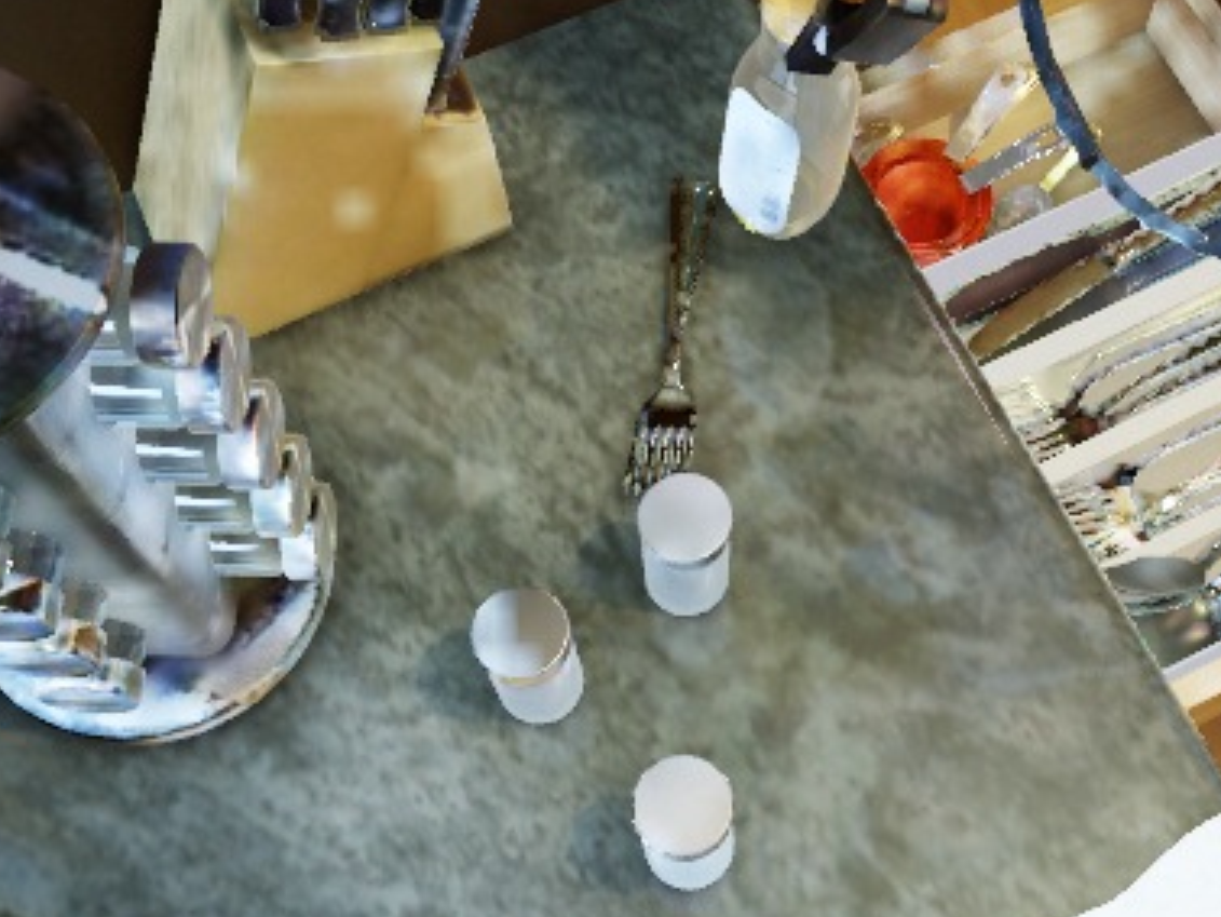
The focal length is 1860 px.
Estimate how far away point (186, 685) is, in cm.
89.5
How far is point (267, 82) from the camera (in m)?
0.809
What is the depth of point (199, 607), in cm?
85.1
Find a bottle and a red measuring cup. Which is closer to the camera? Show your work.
Bottle: pixel (775, 196), depth ≈ 90.8 cm
Red measuring cup: pixel (934, 218), depth ≈ 118.8 cm
Compare the depths: 90.8 < 118.8
Closer: bottle
